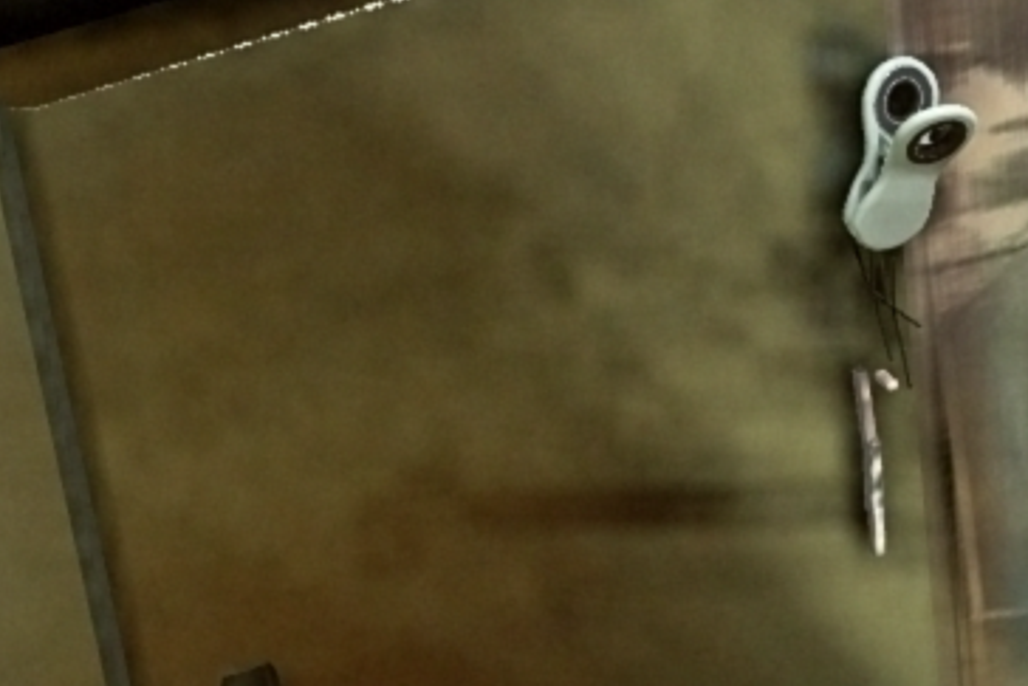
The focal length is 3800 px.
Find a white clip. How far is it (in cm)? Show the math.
Location: (899, 167)
Endpoints: (851, 234), (934, 81)
Size in pixels = √((934 − 851)² + (234 − 81)²) = 174 px
True size ≈ 6.5 cm
Distance = focal length × true size ÷ size in pixels = 3800 × 6.5 ÷ 174 = 142.0 cm
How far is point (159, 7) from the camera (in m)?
1.363
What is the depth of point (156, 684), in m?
1.427
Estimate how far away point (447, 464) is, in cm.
143.7
